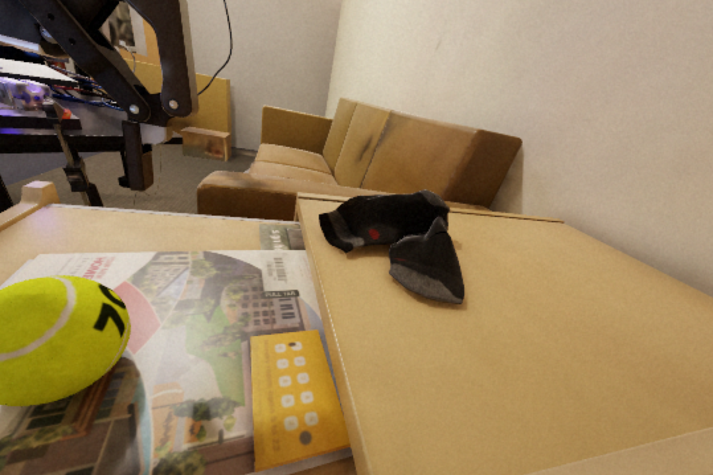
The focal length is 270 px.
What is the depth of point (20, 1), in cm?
10.9
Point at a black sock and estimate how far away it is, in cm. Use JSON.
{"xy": [364, 218], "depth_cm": 32.6}
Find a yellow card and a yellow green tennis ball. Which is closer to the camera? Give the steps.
Yellow card: pixel (311, 413), depth ≈ 16.5 cm
Yellow green tennis ball: pixel (62, 355), depth ≈ 12.8 cm
Comparison: 12.8 < 16.5
Answer: yellow green tennis ball
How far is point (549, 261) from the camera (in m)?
0.37
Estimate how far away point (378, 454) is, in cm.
12.9
